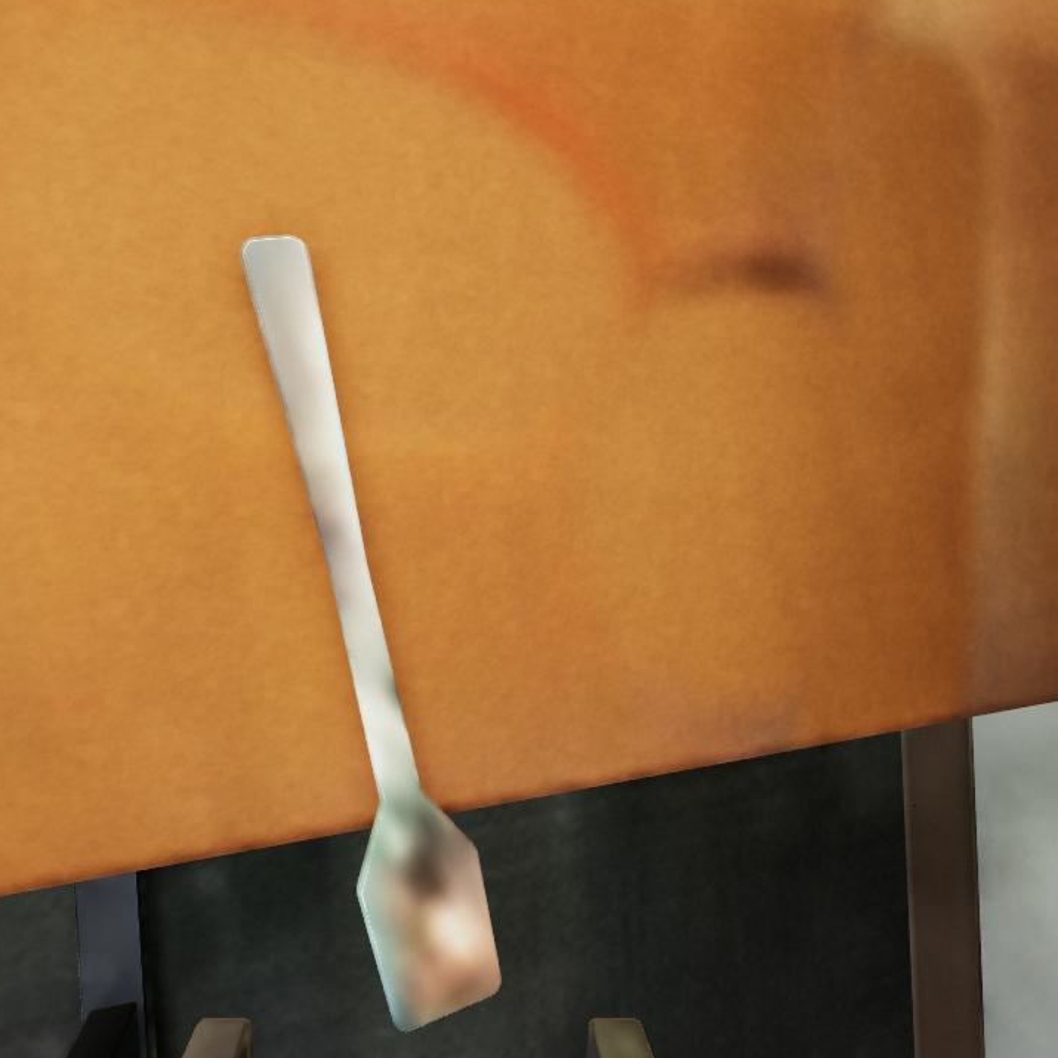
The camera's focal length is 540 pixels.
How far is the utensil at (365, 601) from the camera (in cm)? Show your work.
True size ≈ 14.7 cm
Endpoints: (297, 236), (444, 1016)
Apparent size = sqrt((444 - 297)^2 + (1016 - 236)^2) = 794 px
Depth = focal length * true size / apparent size = 540 * 14.7 / 794 = 10.0 cm
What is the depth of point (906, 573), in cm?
13.6
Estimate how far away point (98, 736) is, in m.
0.092
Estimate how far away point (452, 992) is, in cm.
10.5
